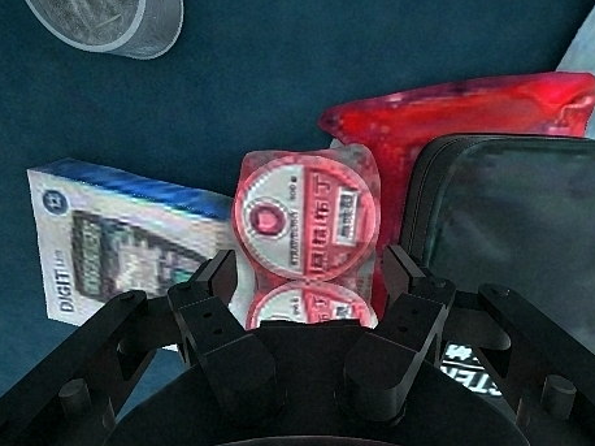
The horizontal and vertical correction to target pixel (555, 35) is 14 cm to the right and 12 cm up.
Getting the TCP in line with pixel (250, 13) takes 3 cm to the left and 13 cm up.
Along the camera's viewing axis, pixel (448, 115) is 17 cm out.
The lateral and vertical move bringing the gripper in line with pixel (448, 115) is 8 cm to the right and 8 cm up.
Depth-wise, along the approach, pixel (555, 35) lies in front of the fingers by 4 cm.
